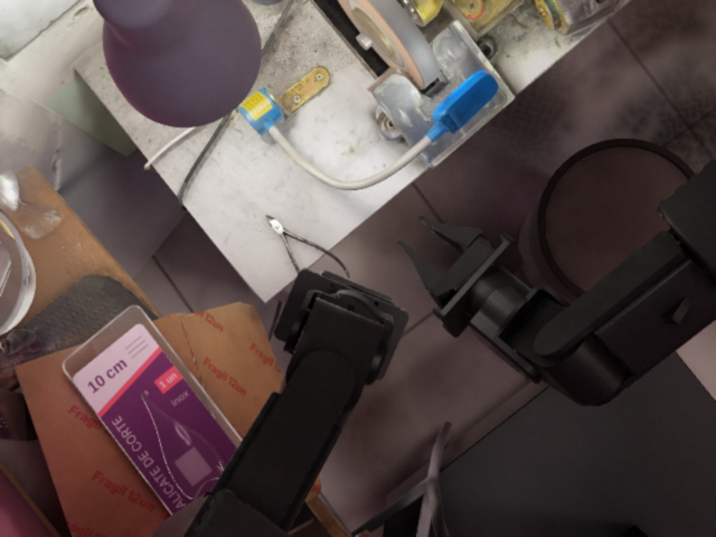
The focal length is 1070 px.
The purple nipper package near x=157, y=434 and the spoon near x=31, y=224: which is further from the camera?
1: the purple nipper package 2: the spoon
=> 2
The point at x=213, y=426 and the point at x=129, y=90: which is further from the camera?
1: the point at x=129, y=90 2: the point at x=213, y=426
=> 2
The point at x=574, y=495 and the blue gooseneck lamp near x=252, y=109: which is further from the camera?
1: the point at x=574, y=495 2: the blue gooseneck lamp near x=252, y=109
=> 1
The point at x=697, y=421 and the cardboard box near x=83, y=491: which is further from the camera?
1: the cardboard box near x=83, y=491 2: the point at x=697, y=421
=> 2
